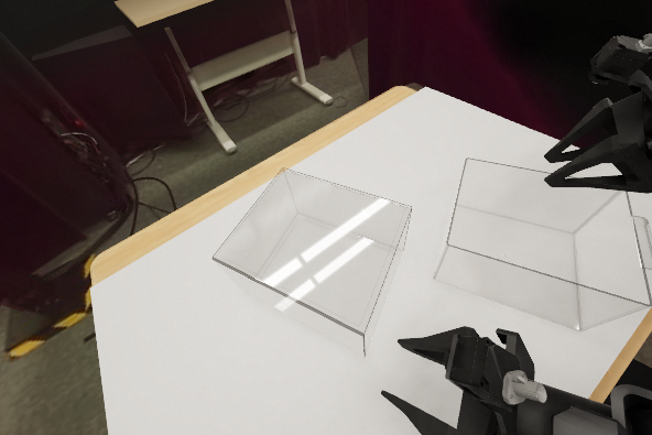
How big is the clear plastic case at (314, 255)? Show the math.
Physical span ≈ 22.2 cm
Endpoints: (235, 227), (391, 283)
Span in the image = sqrt((391 - 235)^2 + (283 - 227)^2) = 166 px
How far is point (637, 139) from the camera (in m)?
0.236
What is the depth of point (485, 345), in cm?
14.3
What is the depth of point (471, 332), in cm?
21.6
